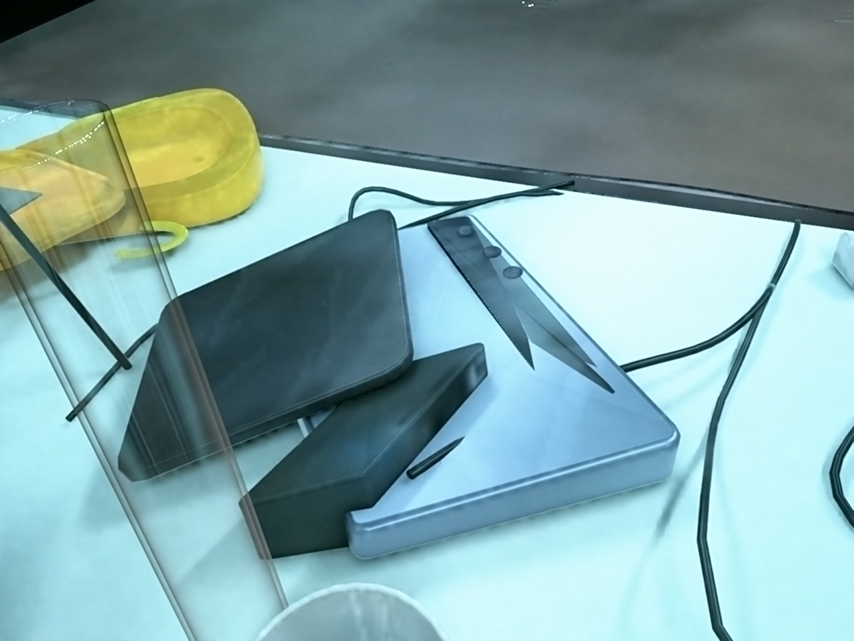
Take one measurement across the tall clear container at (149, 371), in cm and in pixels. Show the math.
True span ~ 2.9 cm
Edge pixels: (69, 400), (198, 354)
Span in the image = sqrt((198 - 69)**2 + (400 - 354)**2) = 137 px
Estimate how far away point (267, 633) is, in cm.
22.4
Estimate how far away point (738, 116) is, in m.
0.597
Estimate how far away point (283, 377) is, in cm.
39.0
